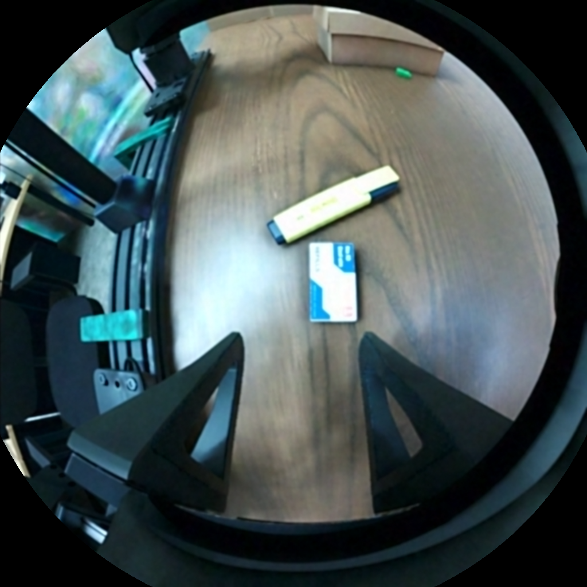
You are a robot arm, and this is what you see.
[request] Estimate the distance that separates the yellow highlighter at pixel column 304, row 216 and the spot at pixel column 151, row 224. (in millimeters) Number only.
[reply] 135
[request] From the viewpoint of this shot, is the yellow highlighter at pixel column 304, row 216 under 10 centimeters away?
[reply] Nope
